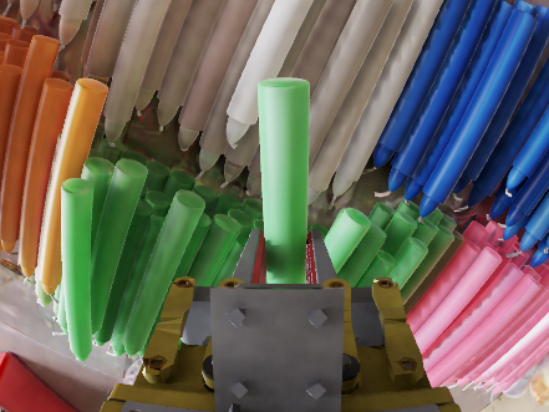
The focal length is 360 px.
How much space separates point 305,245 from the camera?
0.627ft

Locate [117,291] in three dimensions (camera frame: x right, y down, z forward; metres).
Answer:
(-0.143, 0.078, 0.302)

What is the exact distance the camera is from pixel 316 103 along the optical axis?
260 mm

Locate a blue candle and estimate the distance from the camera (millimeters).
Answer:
(442,37), 238 millimeters

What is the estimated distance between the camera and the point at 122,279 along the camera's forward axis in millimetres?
295

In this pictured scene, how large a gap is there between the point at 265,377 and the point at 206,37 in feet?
0.784

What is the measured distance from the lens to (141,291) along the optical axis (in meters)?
0.280

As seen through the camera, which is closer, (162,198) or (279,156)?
(279,156)

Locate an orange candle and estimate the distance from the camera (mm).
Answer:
(18, 157), 234 mm

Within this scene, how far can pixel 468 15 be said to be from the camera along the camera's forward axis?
23.1cm

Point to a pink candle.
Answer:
[523,319]

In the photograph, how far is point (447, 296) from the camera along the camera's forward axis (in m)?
0.344

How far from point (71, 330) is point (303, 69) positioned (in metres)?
0.288

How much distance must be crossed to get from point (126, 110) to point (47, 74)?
69mm

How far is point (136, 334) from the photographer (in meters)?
0.300

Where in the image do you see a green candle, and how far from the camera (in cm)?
(279,122), 15.0 cm

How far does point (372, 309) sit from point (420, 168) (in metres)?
0.201

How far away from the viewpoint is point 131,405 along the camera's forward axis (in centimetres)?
7.7

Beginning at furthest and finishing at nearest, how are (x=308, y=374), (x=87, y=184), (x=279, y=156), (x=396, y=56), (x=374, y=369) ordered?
(x=396, y=56) → (x=87, y=184) → (x=279, y=156) → (x=374, y=369) → (x=308, y=374)

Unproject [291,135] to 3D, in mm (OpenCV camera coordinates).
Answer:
(7, -30, 153)

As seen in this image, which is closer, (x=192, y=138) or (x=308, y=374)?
(x=308, y=374)
